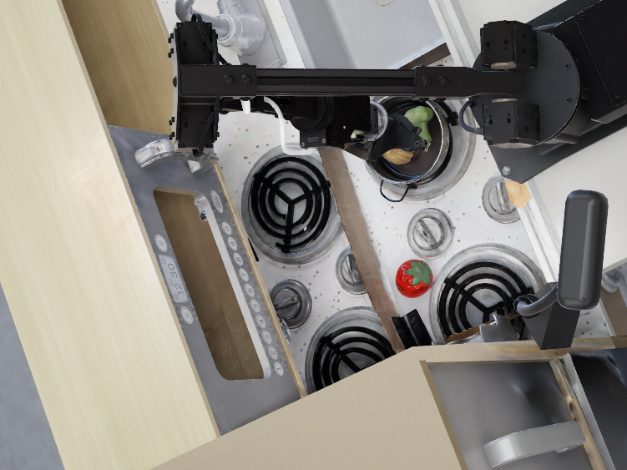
Query: In this picture, how far from the camera is the point at [460, 227]? Use cm. Answer in JSON.
Result: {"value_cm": 187}
Query: What's the straight distance from the point at [314, 138] over to the point at [310, 296]? Use cm. Answer in JSON.
Result: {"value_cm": 39}
Query: What's the z-distance of the point at [235, 74] from the camera? Use cm. Answer in JSON.
Result: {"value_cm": 138}
Query: The point at [326, 212] is how far from the camera? Use cm. Answer in JSON.
Result: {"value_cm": 192}
Query: Tell me how far it is between the point at [235, 74] and the point at [466, 201]. Use cm. Answer in JSON.
Result: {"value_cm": 54}
Query: What's the camera depth reading for the point at [516, 400]? Use cm. Answer in JSON.
Result: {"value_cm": 152}
